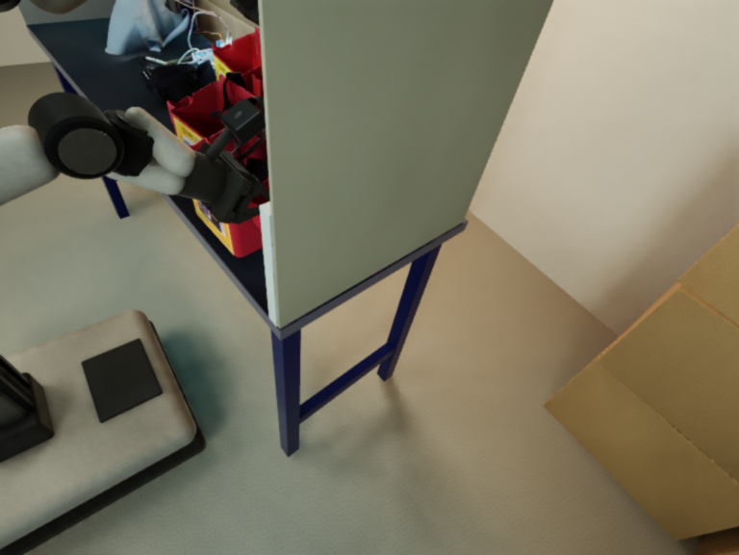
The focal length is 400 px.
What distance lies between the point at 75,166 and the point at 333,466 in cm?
107.4

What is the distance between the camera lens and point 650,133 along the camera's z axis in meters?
1.328

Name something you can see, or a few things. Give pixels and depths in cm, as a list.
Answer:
- black strap (175, 85): 100.9 cm

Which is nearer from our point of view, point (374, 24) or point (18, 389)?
point (374, 24)

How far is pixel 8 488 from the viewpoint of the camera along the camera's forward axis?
0.879 m

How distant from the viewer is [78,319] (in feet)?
4.579

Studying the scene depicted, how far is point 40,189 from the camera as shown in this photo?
1790 mm

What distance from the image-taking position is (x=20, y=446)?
90.8 centimetres

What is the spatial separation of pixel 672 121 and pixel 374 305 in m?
1.177

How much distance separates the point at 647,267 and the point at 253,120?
1566 mm

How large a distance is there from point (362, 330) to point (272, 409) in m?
0.436

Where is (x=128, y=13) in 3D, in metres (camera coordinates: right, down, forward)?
(-0.680, -0.742, 1.122)

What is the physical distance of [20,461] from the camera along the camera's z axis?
36.06 inches

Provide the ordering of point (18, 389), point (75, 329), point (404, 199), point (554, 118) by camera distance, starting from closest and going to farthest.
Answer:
point (404, 199) < point (18, 389) < point (75, 329) < point (554, 118)

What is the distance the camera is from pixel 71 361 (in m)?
1.084

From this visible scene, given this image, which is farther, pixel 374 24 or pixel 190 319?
pixel 190 319

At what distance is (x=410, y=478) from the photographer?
1201 millimetres

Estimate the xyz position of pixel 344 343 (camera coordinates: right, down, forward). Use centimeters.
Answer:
(-9.5, 24.5, 148.0)
